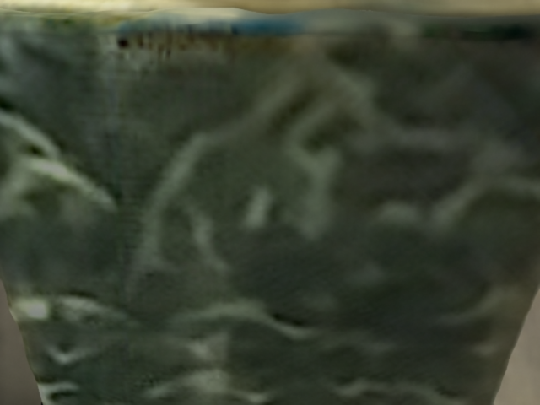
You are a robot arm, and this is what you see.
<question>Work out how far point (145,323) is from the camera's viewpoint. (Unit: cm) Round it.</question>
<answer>Approximately 8 centimetres.</answer>
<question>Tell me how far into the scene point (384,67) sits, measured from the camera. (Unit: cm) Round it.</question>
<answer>Approximately 6 centimetres.</answer>
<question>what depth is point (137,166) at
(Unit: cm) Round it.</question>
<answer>Approximately 7 centimetres.</answer>
